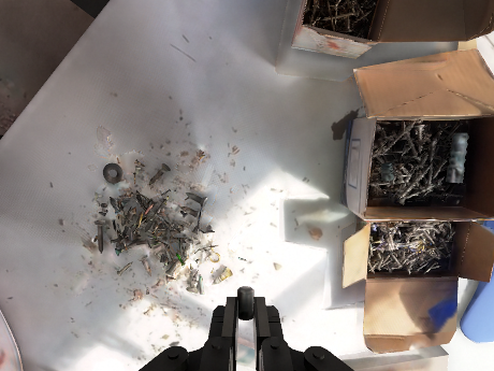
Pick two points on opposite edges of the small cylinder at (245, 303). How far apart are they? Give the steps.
True size ~ 1.9 cm
Edge pixels: (245, 286), (245, 320)
Size in the image = 320 - 286 = 34 px
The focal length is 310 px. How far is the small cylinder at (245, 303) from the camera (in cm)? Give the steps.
Depth = focal length * true size / size in the image = 310 * 1.9 / 34 = 17.3 cm
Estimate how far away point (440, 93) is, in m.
0.25
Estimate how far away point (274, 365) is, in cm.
12.8
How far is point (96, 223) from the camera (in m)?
0.31
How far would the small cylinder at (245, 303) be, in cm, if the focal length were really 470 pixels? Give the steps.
Depth = focal length * true size / size in the image = 470 * 1.9 / 34 = 26.3 cm
